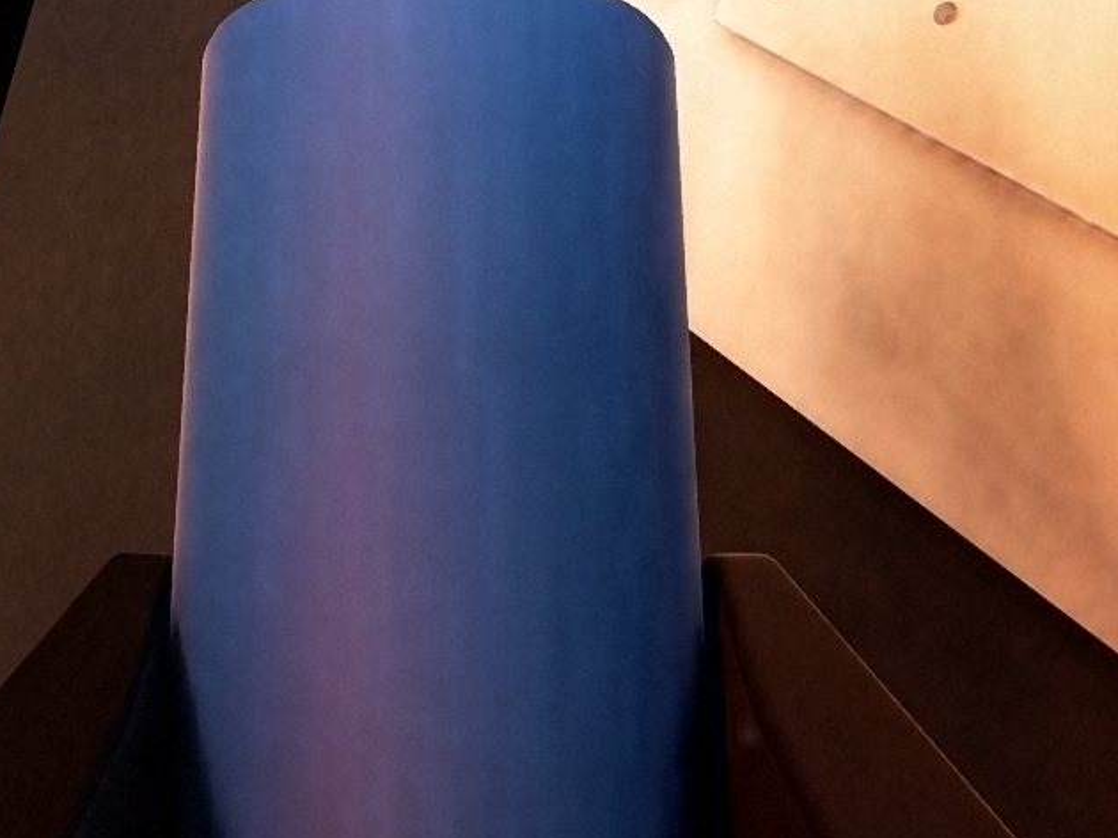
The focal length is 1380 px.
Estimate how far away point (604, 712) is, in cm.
7.2
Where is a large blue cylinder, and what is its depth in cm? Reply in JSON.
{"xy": [400, 698], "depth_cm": 7.0}
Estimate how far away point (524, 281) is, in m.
0.077
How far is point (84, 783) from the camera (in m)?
0.068
